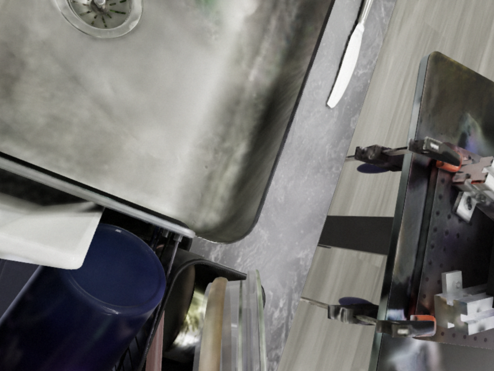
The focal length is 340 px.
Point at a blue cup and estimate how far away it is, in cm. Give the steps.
Location: (8, 368)
Edge pixels: (17, 295), (114, 366)
Size in the image = sqrt((114 - 17)**2 + (366 - 295)**2) = 120 px
True size ~ 6.2 cm
Depth = focal length * true size / size in the image = 340 * 6.2 / 120 = 17.6 cm
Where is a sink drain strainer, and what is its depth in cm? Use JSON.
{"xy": [92, 7], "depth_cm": 48.2}
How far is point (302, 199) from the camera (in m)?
0.401
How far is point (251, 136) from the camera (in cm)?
51.7
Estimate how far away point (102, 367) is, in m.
0.176
